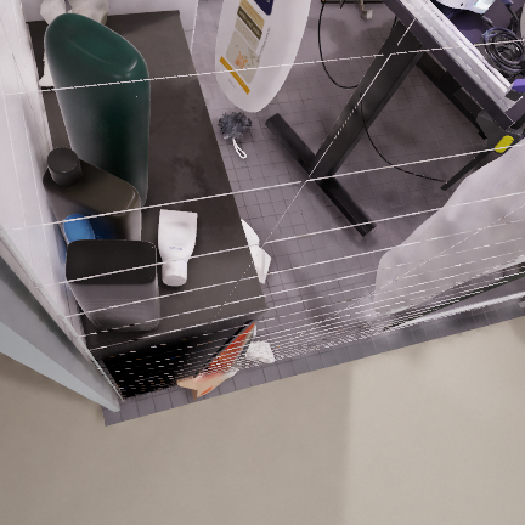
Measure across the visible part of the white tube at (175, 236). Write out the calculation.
True size ≈ 4.3 cm
Edges: (158, 235), (195, 238)
Size in the image = √((195 − 158)² + (238 − 235)²) = 37 px
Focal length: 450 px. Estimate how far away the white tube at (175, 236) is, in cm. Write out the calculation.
Depth = focal length × true size / size in the image = 450 × 4.3 / 37 = 52.3 cm
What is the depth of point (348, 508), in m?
1.43
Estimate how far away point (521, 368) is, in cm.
165.7
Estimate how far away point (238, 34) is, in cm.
52.3
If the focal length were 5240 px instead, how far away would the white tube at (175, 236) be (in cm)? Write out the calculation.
Depth = focal length × true size / size in the image = 5240 × 4.3 / 37 = 609.0 cm
